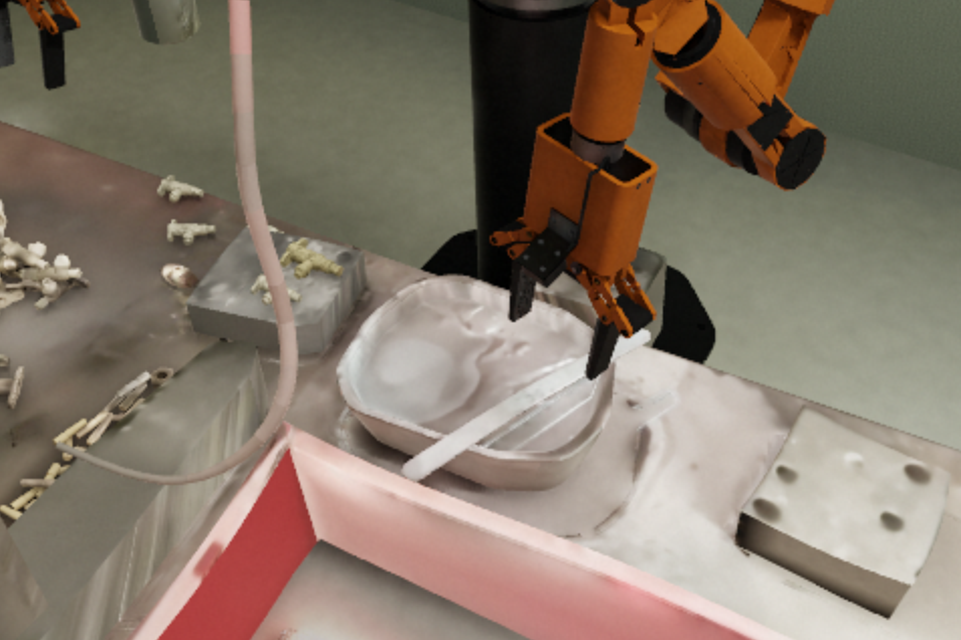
### In the real world, how wide is the block?
A: 40 millimeters B: 139 millimeters C: 61 millimeters D: 92 millimeters
B

### I'm trying to tell which is farther from the camera, the block or the yellowish fitting located at (293, 250).
A: the block B: the yellowish fitting
B

